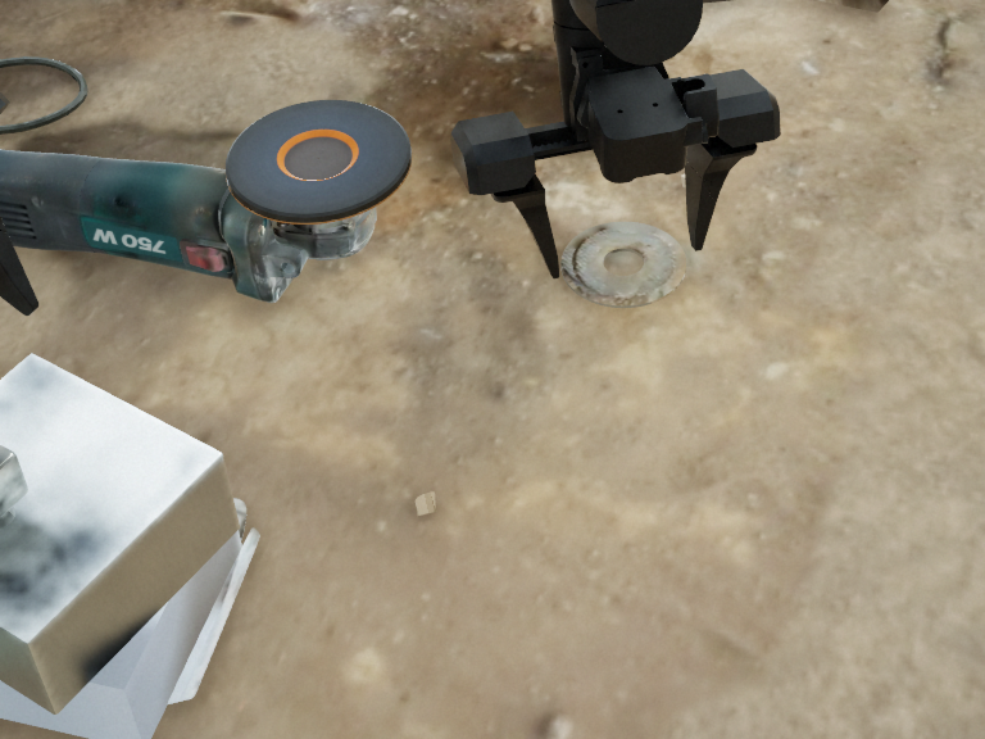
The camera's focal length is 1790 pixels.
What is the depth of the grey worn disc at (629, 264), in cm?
109.4
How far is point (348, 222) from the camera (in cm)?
104.6
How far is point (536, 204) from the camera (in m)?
1.045
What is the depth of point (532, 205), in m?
1.046
